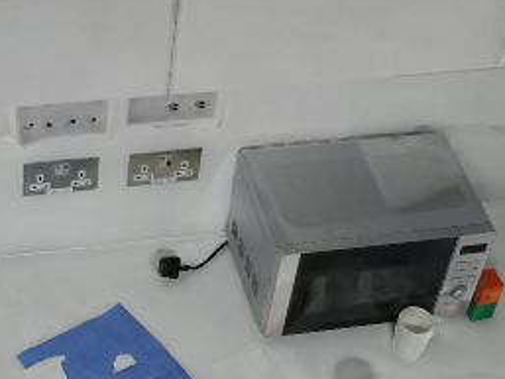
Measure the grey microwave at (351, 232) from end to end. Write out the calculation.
Actual span ≈ 51.5 cm
Opposite edges: (230, 246), (488, 218)
Span in pixels = √((488 - 230)² + (246 - 218)²) = 260 px
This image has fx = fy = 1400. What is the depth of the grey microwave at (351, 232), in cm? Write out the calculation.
Distance = focal length × actual span / span in pixels = 1400 × 51.5 / 260 = 277.3 cm
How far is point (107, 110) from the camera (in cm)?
258.7
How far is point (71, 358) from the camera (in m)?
2.652
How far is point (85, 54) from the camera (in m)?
2.106
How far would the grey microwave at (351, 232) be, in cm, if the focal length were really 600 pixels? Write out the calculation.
Distance = focal length × actual span / span in pixels = 600 × 51.5 / 260 = 118.8 cm
